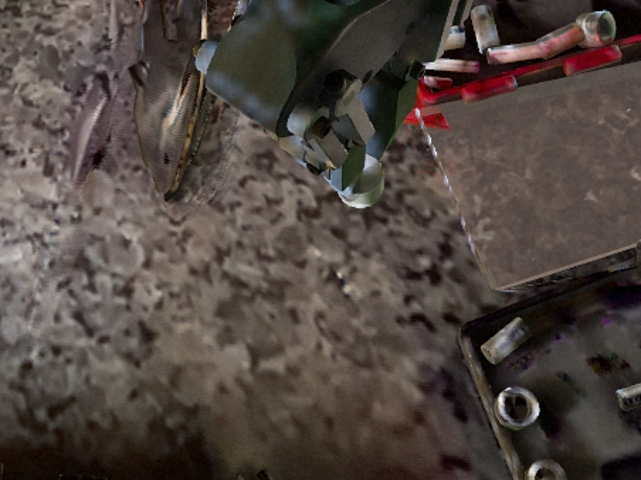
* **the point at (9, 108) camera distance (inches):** 16.6
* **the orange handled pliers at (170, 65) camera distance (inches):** 16.1
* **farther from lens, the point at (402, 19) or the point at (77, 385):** point at (77, 385)
